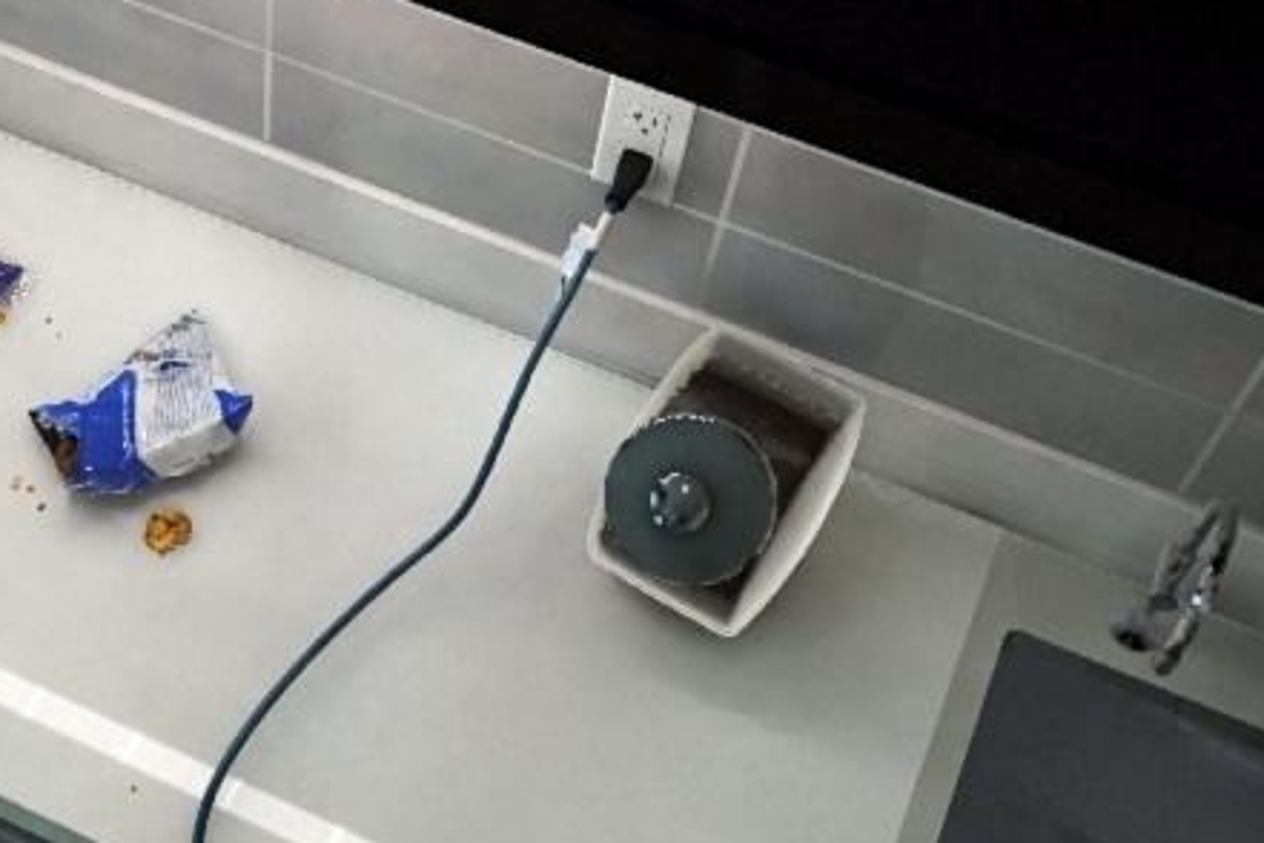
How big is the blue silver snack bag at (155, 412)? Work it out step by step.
Real size ≈ 15.9 cm
Edges: (60, 472), (223, 371)
Apparent size = √((223 - 60)² + (472 - 371)²) = 192 px
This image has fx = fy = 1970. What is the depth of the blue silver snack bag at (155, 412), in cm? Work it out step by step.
Distance from the camera = focal length × real size / apparent size = 1970 × 15.9 / 192 = 163.1 cm
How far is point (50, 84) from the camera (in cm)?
178.9
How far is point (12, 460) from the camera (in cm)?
163.5
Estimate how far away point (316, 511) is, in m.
1.619
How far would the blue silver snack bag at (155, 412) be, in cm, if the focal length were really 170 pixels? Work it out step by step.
Distance from the camera = focal length × real size / apparent size = 170 × 15.9 / 192 = 14.1 cm
